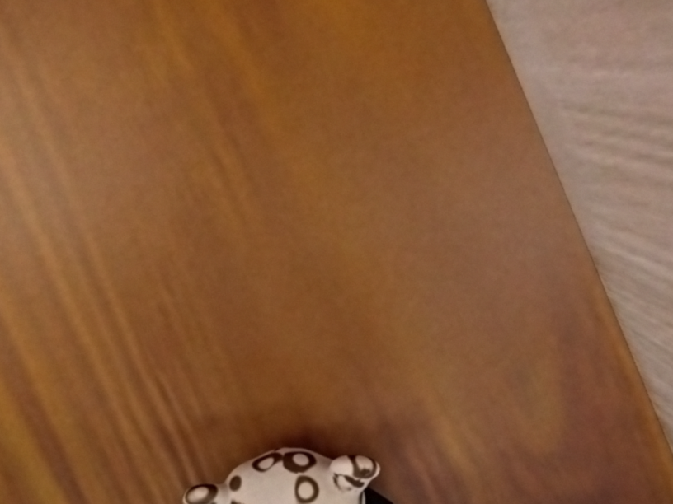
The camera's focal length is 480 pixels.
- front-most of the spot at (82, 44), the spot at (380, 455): spot at (82, 44)
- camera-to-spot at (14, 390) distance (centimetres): 15.9
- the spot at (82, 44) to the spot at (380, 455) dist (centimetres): 17.2
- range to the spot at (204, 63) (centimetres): 15.0
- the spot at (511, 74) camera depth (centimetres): 16.0
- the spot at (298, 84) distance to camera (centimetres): 15.4
